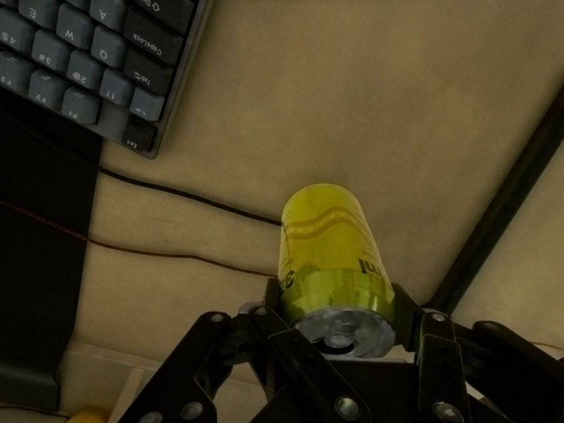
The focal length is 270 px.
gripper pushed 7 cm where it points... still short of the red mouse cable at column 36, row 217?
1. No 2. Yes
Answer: 2. Yes
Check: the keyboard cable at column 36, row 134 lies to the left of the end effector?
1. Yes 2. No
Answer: 1. Yes
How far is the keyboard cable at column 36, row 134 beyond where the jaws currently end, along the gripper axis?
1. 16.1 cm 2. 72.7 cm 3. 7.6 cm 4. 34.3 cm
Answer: 3. 7.6 cm
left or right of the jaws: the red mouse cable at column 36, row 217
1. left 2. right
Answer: 1. left
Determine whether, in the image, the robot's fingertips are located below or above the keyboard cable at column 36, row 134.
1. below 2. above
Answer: 1. below
